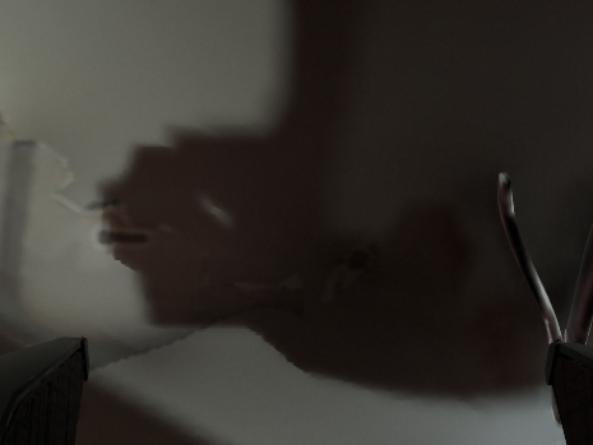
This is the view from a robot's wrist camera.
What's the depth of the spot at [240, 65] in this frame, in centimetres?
13.9 centimetres
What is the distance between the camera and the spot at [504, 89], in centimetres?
14.6 centimetres
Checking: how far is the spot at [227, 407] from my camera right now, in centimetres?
19.9 centimetres
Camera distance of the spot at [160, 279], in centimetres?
17.0 centimetres
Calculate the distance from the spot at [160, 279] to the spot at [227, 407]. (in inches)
1.7 inches
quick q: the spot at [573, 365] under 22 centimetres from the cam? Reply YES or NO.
YES
